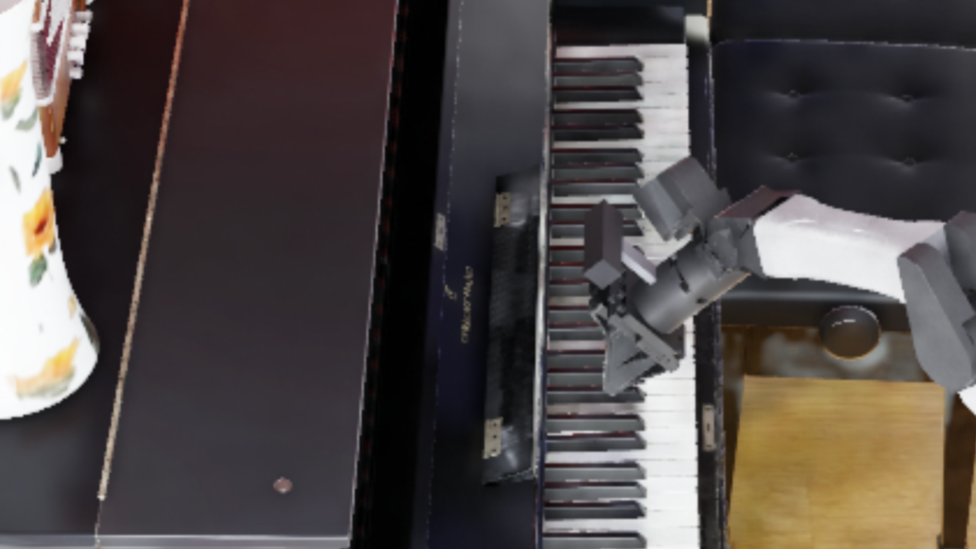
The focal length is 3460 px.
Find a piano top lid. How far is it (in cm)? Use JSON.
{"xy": [293, 163], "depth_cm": 272.4}
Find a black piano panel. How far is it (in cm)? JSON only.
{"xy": [474, 392], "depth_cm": 317.7}
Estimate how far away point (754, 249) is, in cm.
306.1
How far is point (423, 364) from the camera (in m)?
3.044
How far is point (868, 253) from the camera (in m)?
2.967
